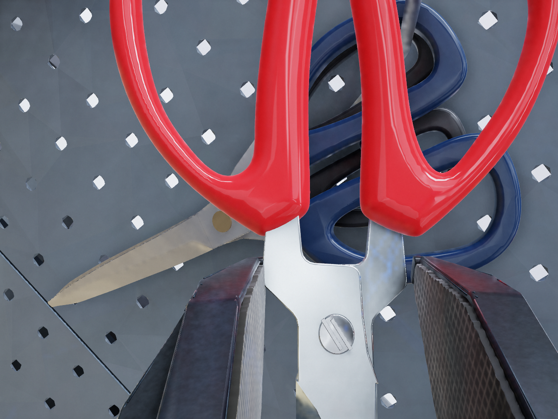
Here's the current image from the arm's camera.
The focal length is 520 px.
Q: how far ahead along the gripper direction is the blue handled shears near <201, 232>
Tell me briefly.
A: 7.0 centimeters in the pointing direction.
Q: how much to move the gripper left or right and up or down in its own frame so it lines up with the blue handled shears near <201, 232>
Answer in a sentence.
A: It's 3.9 centimeters to the left and 3.2 centimeters down.
